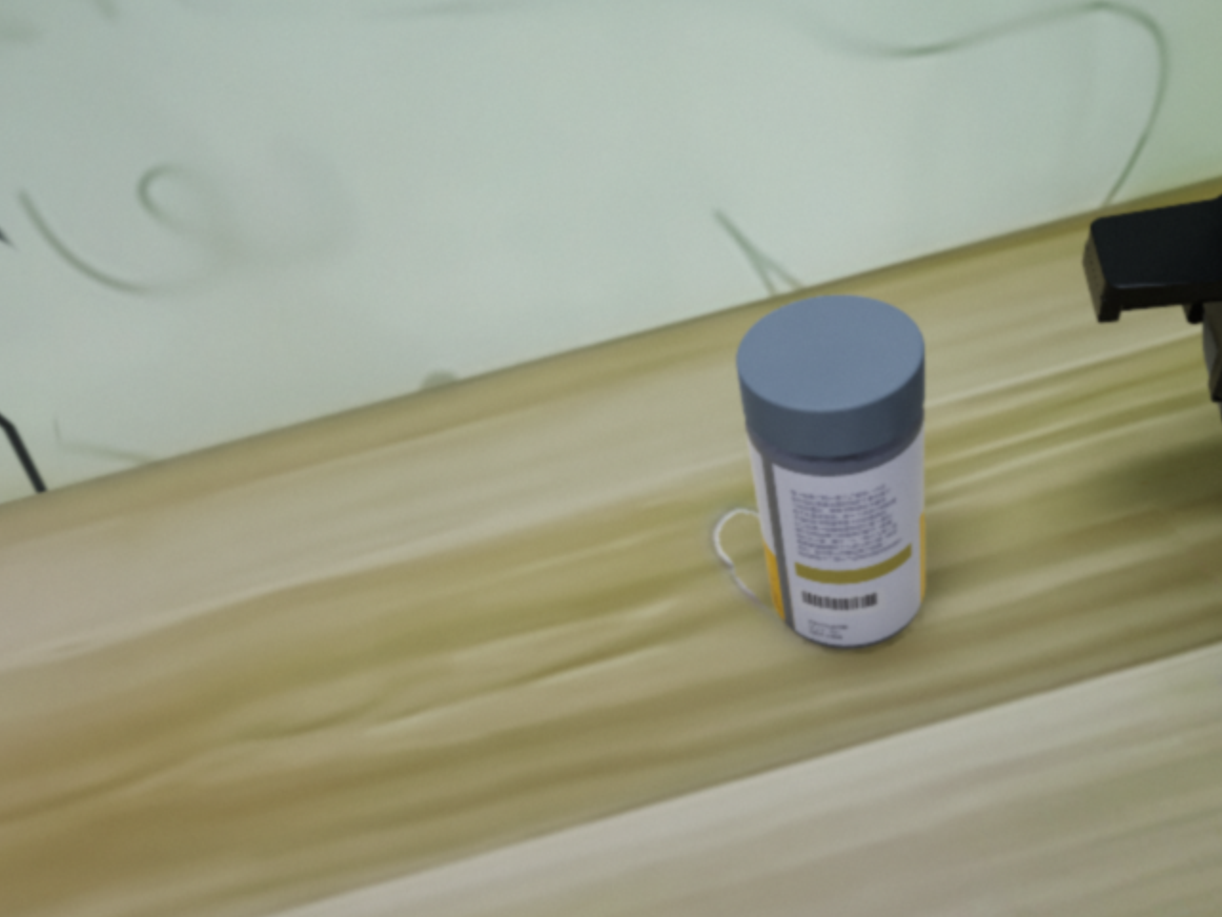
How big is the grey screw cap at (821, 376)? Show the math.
Actual size ≈ 5.0 cm
Opposite edges: (738, 376), (924, 376)
Apparent size = 924 - 738 = 186 px
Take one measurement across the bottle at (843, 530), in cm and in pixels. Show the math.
Actual size ≈ 4.9 cm
Opposite edges: (762, 537), (924, 525)
Apparent size = √((924 - 762)² + (537 - 525)²) = 162 px
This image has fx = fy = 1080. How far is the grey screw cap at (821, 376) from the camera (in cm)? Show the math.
Depth = focal length · actual size / apparent size = 1080 · 5.0 / 186 = 29.0 cm
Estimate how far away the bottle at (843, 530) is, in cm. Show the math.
Depth = focal length · actual size / apparent size = 1080 · 4.9 / 162 = 32.7 cm
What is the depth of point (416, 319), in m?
0.474
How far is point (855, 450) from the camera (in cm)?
29.0
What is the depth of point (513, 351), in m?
0.498
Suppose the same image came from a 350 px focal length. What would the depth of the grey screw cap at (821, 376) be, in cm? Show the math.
Depth = focal length · actual size / apparent size = 350 · 5.0 / 186 = 9.4 cm
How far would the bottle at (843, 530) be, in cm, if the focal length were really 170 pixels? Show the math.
Depth = focal length · actual size / apparent size = 170 · 4.9 / 162 = 5.1 cm
